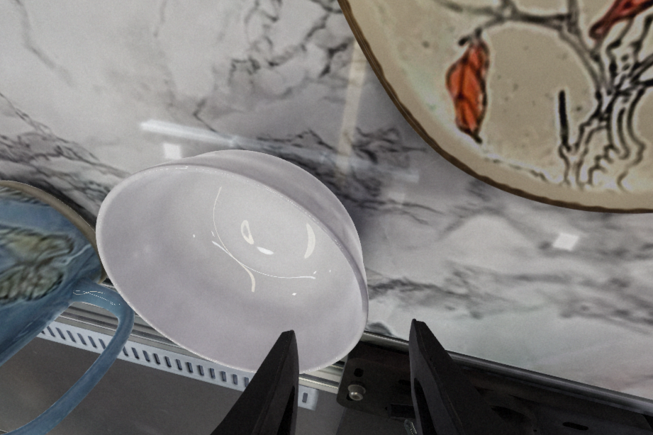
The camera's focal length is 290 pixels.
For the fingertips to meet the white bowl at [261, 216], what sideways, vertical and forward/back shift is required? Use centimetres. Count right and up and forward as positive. [-4.2, +0.8, +6.7]
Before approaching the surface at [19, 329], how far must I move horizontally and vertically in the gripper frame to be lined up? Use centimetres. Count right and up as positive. [-16.5, -4.2]
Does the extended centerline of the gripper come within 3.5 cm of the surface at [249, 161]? no
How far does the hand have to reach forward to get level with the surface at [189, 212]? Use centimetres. 6.6
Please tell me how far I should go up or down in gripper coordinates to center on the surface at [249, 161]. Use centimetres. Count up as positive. +4.9
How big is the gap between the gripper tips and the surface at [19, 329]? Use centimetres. 17.5
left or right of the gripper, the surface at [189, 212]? left
